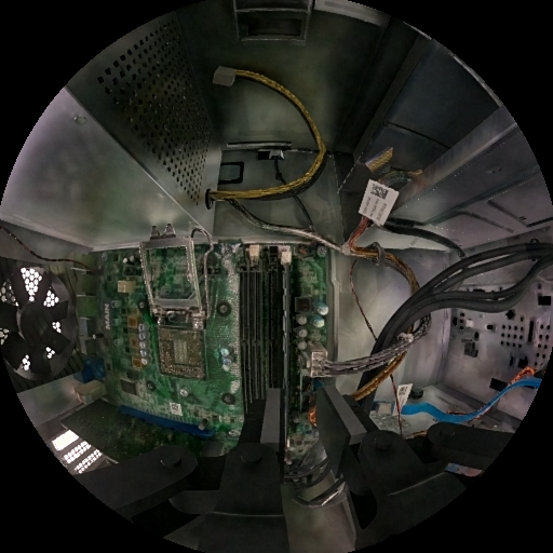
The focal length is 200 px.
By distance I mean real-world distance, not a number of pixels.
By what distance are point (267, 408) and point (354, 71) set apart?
0.607 feet

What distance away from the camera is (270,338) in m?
0.14

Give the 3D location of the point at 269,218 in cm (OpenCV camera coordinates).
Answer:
(-0.6, -4.8, 15.8)

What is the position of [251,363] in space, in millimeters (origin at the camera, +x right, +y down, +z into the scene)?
(-19, 66, 138)

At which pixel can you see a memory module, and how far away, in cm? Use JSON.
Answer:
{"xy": [287, 366], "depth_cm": 10.7}

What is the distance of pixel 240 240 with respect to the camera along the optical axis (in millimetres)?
153

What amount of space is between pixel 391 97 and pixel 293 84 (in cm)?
6.8

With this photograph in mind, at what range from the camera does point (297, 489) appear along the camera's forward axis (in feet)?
0.35

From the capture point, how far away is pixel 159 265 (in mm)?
143

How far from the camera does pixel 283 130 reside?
13.7cm

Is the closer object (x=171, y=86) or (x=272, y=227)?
(x=171, y=86)

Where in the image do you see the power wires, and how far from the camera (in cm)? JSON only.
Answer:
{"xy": [408, 341], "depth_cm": 8.6}

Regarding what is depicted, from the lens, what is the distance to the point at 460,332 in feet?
0.45

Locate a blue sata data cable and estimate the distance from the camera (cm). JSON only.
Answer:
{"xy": [445, 418], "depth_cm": 8.0}

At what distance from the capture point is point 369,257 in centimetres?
12.9

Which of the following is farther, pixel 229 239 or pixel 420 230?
pixel 229 239

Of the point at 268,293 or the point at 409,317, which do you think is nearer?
the point at 409,317

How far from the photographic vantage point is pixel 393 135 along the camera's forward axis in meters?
0.08

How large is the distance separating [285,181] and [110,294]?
7.60 inches

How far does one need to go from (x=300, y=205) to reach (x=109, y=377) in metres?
0.25
